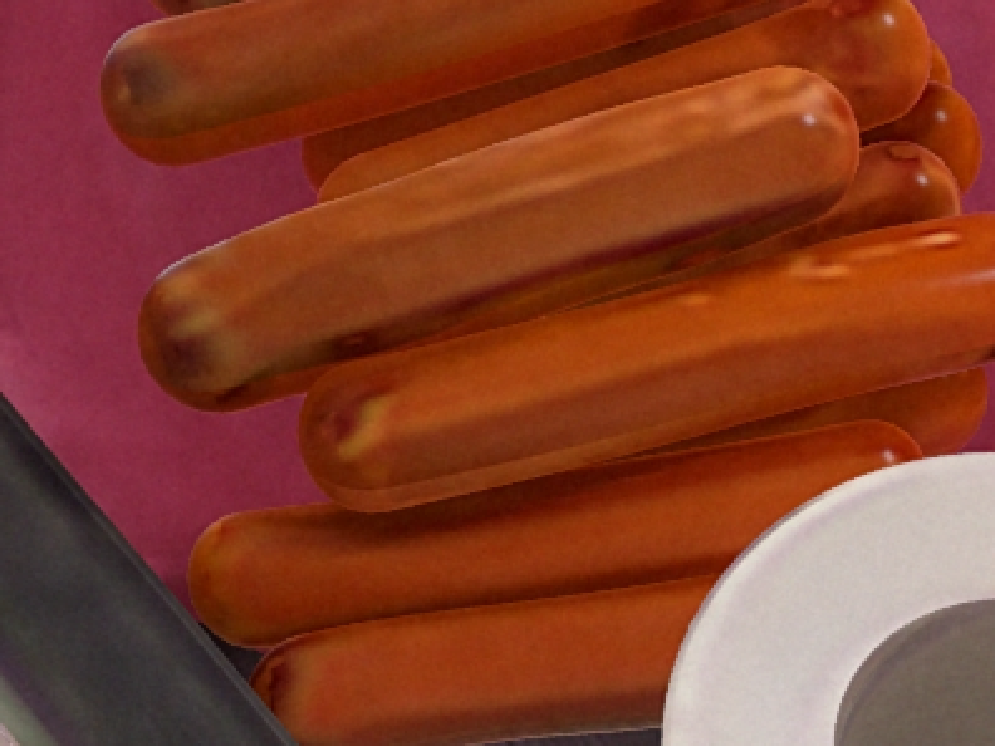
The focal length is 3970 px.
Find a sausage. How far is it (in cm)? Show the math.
Location: (614, 192)
Edges: (140, 356), (854, 118)
Apparent size = √((854 - 140)² + (356 - 118)²) = 753 px
Real size ≈ 11.6 cm
Distance = focal length × real size / apparent size = 3970 × 11.6 / 753 = 61.2 cm
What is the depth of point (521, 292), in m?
0.615
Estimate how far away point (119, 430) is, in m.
0.655
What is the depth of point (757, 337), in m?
0.613
